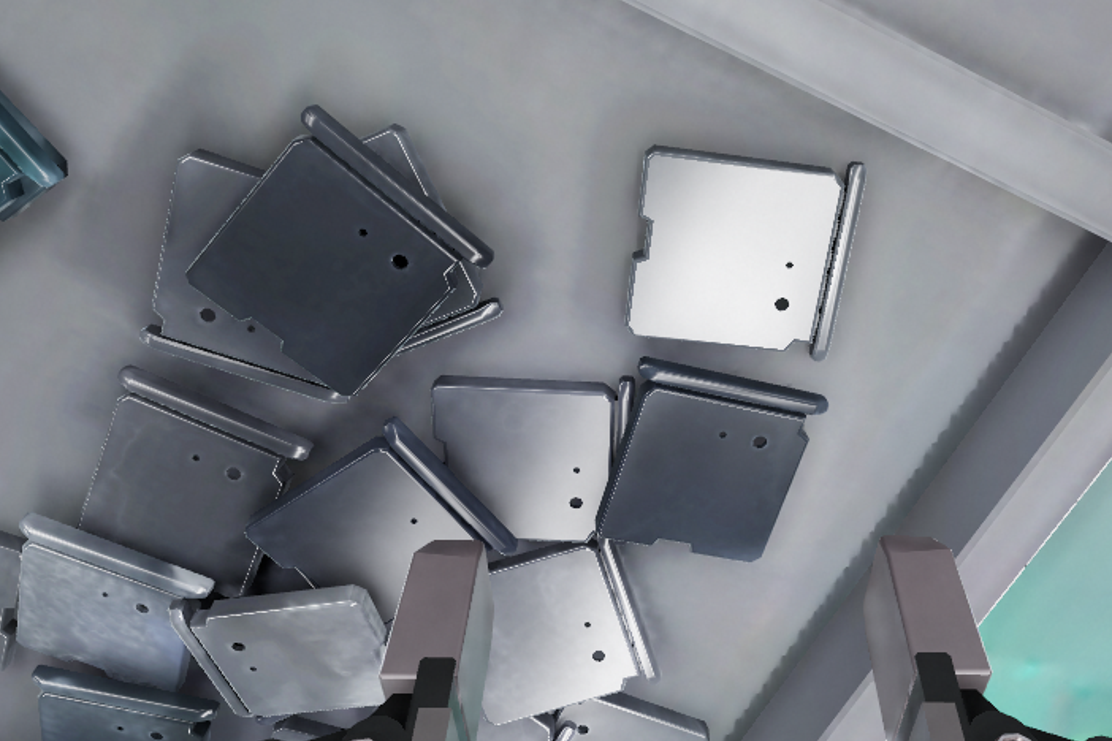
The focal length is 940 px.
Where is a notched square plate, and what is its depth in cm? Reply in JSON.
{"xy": [716, 285], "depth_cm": 18.0}
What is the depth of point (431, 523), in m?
0.194
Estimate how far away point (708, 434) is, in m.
0.190
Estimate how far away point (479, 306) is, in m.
0.184
